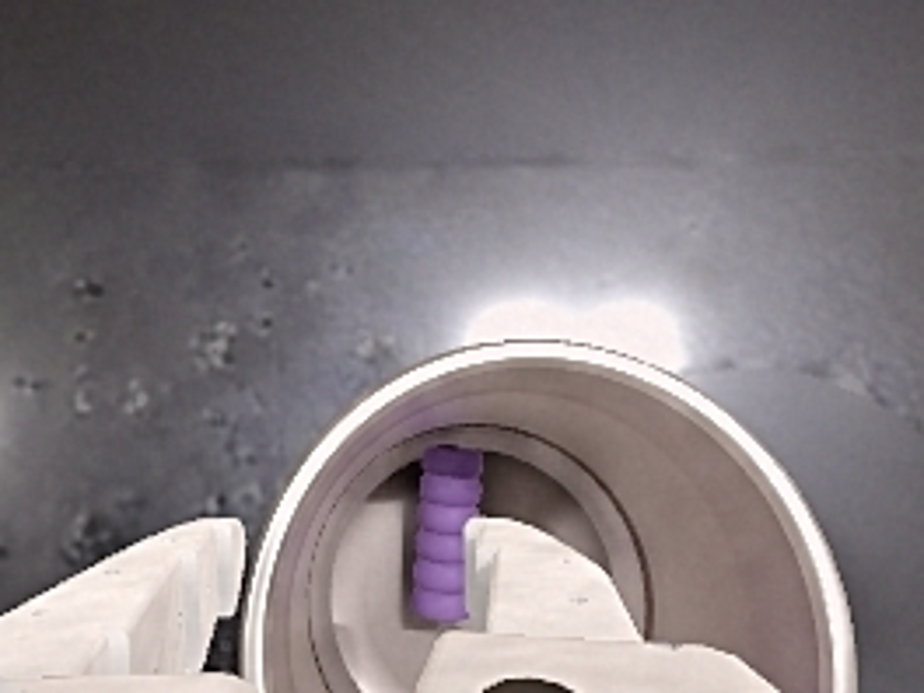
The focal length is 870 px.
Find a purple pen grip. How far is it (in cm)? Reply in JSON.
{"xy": [442, 544], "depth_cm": 19.2}
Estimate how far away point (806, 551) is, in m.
0.13
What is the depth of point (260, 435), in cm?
22.7
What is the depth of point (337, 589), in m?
0.20
